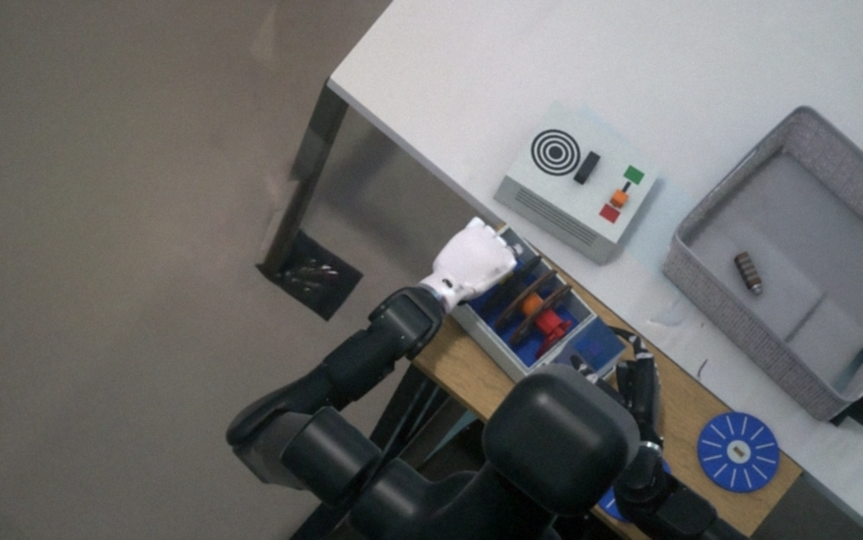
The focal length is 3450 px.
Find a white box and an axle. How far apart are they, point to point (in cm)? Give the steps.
White box: pixel (582, 176), depth ≈ 455.8 cm
Axle: pixel (512, 283), depth ≈ 450.4 cm
Offset across the image ≈ 17.0 cm
Depth offset = 455.8 - 450.4 = 5.4 cm
Straight-line distance = √(offset across the image² + depth offset²) = √(17.0² + 5.4²) = 17.8 cm
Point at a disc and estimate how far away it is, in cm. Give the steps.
Position in the image: (755, 434)
Edges: (708, 422), (768, 482)
Size in the image = √((768 - 708)² + (482 - 422)²) = 85 px
Actual size ≈ 11.1 cm
Distance from the camera = focal length × actual size / size in the image = 3450 × 11.1 / 85 = 450.5 cm
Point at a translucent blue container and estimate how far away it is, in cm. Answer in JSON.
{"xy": [599, 353], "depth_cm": 444.2}
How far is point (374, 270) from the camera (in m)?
5.392
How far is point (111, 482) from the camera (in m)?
5.178
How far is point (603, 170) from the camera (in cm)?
459.1
